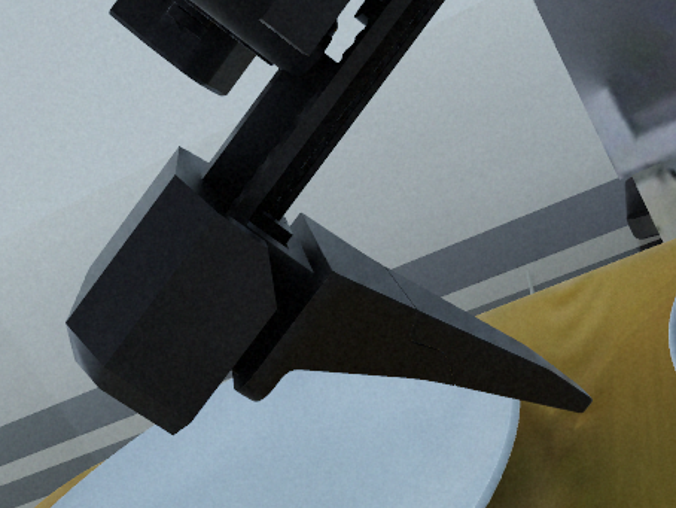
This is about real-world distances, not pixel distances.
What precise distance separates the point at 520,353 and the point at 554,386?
11 millimetres

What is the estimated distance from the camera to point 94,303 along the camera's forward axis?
7.52 inches

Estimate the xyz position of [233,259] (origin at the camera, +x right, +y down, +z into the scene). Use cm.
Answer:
(-1.8, 0.1, 18.5)

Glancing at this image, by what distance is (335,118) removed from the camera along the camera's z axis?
0.684 feet

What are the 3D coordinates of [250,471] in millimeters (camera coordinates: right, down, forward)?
(-34, 86, 425)

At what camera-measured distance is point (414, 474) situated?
1.155ft

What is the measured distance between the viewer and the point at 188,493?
17.05 inches

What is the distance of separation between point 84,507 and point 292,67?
302 mm

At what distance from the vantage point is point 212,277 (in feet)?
0.61

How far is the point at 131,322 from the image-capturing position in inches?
7.32

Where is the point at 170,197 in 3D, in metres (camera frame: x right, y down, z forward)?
(-0.029, -0.010, 0.189)

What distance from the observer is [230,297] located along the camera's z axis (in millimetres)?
186

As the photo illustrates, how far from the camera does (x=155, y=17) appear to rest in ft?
0.83

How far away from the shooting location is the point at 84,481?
462 millimetres

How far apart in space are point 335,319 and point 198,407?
29mm

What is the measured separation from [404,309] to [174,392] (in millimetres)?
44
